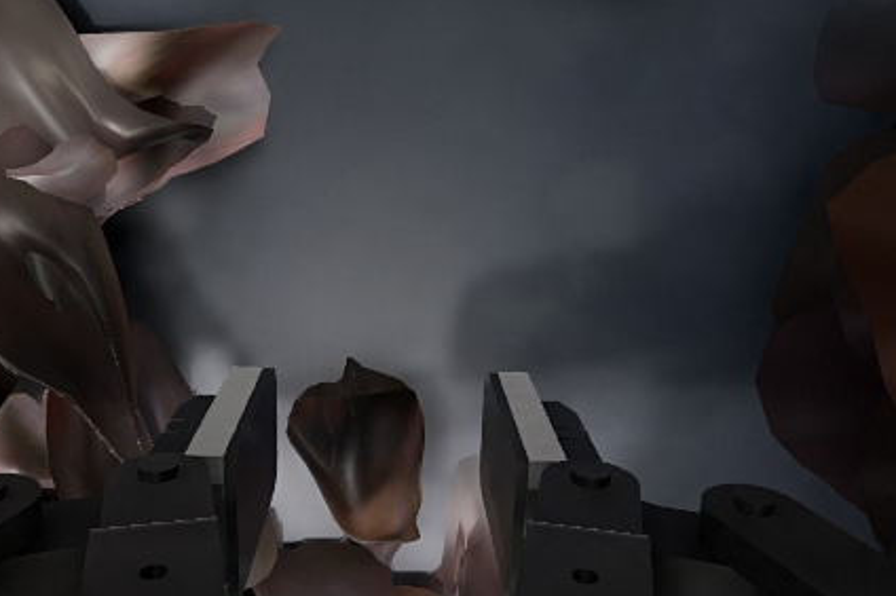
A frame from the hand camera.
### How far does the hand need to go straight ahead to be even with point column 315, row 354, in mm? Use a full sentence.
Looking down the gripper's axis, the fingertips are behind point column 315, row 354 by 36 mm.

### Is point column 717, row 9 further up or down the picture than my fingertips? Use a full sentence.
In the picture, point column 717, row 9 appears further up.

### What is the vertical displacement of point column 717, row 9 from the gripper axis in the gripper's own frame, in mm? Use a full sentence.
In the wrist camera image, the vertical offset of point column 717, row 9 from the gripper's pointing line is 68 mm up.

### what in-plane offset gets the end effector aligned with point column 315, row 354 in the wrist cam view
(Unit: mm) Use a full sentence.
The horizontal and vertical correction to target point column 315, row 354 is 13 mm to the left and 2 mm up.

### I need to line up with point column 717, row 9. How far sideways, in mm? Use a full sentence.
The off-center distance of point column 717, row 9 from the gripper centerline is 65 mm to the right.

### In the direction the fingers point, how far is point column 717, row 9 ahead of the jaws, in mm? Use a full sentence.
The along-axis distance from the fingertips to point column 717, row 9 works out to 45 mm.

